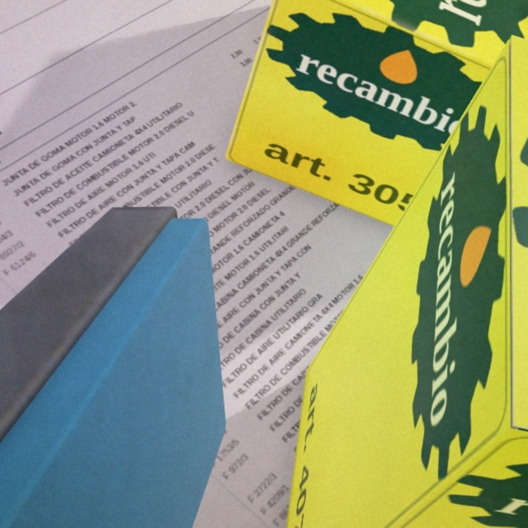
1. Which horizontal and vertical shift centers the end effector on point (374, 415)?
Left: 0.004 m and down: 0.059 m
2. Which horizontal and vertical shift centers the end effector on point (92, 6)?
Left: 0.103 m and up: 0.008 m
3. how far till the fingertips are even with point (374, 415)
0.088 m
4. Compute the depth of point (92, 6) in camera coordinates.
0.318 m
